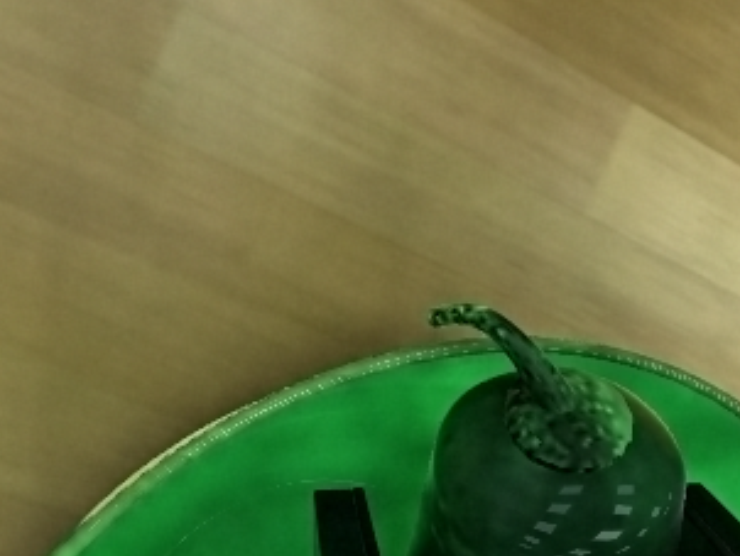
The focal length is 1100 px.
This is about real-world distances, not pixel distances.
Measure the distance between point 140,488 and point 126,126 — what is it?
0.080m

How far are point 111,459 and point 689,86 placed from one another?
0.136 m

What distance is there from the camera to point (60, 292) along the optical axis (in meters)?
0.183

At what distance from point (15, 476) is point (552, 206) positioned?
11.3 centimetres

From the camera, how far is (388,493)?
0.691ft

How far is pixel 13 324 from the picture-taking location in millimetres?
180

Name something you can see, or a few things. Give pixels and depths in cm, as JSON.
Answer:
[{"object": "green vegetable", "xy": [528, 505], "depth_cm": 12.4}]

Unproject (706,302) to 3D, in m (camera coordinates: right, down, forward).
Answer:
(0.071, 0.005, 0.239)

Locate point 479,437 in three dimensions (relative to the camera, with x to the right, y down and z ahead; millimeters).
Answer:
(13, 19, 131)

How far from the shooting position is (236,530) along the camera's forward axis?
0.199 meters

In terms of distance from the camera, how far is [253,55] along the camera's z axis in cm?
19.0

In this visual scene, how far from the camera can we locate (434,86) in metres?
0.205

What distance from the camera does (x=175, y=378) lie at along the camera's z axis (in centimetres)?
19.3

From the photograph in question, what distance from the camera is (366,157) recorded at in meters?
0.202
